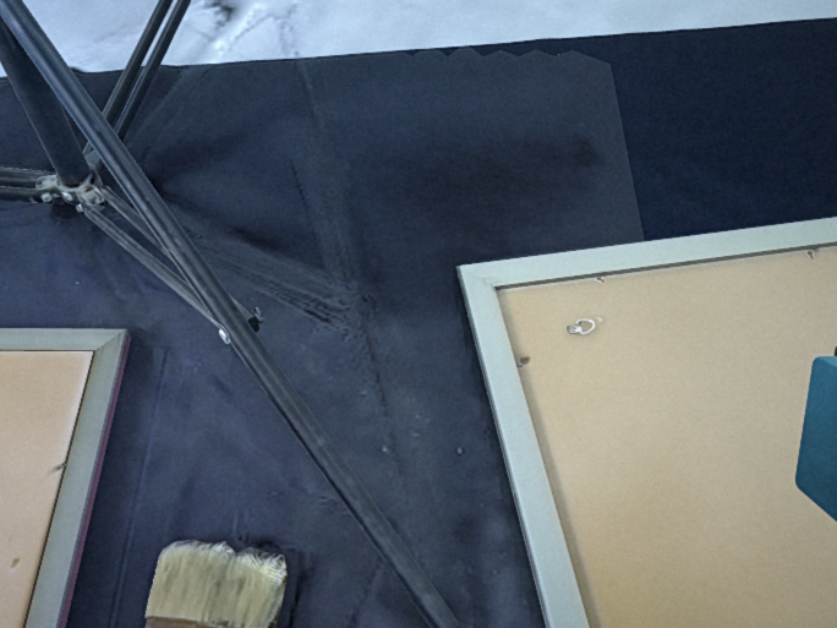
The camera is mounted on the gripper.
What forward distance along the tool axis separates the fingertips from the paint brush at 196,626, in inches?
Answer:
12.2 inches
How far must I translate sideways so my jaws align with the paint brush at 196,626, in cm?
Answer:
left by 10.7 centimetres
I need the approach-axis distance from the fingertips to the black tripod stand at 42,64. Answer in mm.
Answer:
399 millimetres
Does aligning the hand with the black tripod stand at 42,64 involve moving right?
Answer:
no
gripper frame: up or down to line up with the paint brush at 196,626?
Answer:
down
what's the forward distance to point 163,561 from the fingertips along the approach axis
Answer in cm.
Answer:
33.8 centimetres
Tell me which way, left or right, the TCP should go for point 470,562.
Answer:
right
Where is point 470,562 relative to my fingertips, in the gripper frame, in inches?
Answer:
right by 2.4 inches; down by 9.3 inches; forward by 13.9 inches
